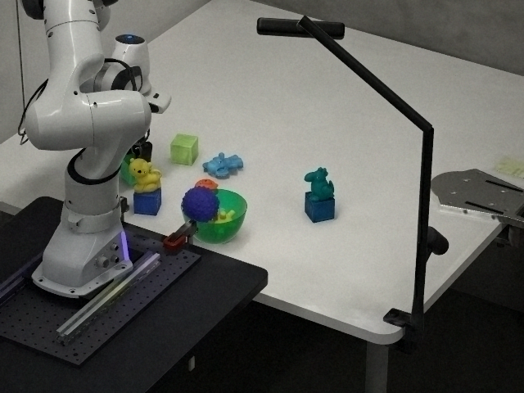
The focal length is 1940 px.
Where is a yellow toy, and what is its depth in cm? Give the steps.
Pixel: (148, 184)
Endpoints: (145, 161), (145, 192)
Apparent size = 192 - 161 = 31 px
Actual size ~ 7.5 cm
Distance = focal length * actual size / apparent size = 1940 * 7.5 / 31 = 469.4 cm
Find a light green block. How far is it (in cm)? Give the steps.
Pixel: (182, 155)
Endpoints: (182, 164), (186, 135)
Apparent size = sqrt((186 - 182)**2 + (164 - 135)**2) = 29 px
Actual size ~ 7.3 cm
Distance = focal length * actual size / apparent size = 1940 * 7.3 / 29 = 488.3 cm
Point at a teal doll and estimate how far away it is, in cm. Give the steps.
Pixel: (326, 188)
Endpoints: (315, 171), (323, 199)
Apparent size = sqrt((323 - 315)**2 + (199 - 171)**2) = 29 px
Actual size ~ 7.0 cm
Distance = focal length * actual size / apparent size = 1940 * 7.0 / 29 = 468.3 cm
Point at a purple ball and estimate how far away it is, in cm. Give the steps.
Pixel: (208, 202)
Endpoints: (183, 197), (217, 209)
Apparent size = sqrt((217 - 183)**2 + (209 - 197)**2) = 36 px
Actual size ~ 8.2 cm
Distance = focal length * actual size / apparent size = 1940 * 8.2 / 36 = 441.9 cm
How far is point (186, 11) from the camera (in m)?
5.40
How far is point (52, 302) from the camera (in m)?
4.01
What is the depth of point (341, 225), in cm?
449.3
